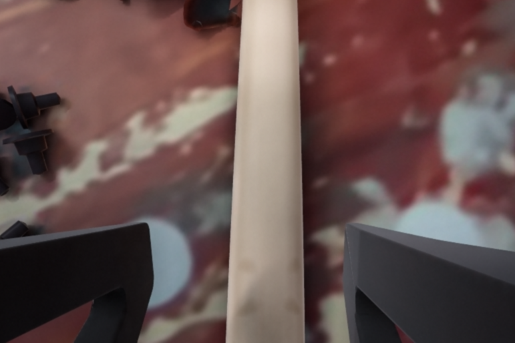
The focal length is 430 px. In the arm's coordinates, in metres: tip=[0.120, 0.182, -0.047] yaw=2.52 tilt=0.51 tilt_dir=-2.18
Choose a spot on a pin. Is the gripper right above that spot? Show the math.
Pin: pixel (33, 150)
Spot straight below the gripper: (256, 253)
Offset right in the picture ≈ -0.070 m
Offset up in the picture ≈ 0.030 m
Picture right, in the arm's axes = (cos(yaw), sin(yaw)) = (cos(2.52), sin(2.52)) = (-0.813, 0.582)
Picture up, in the arm's axes = (-sin(yaw), cos(yaw)) = (-0.582, -0.813)
Move = offset right × picture right + offset up × picture up = -0.070 × (-0.813, 0.582) + 0.030 × (-0.582, -0.813) = (0.039, -0.065) m
New position = tip + move = (0.120, 0.182) + (0.039, -0.065) = (0.159, 0.117) m
Distance to move = √(0.039² + (-0.065)²) = 0.076 m
Lined up (within 0.02 m)? 0.076 ≥ 0.02, so no
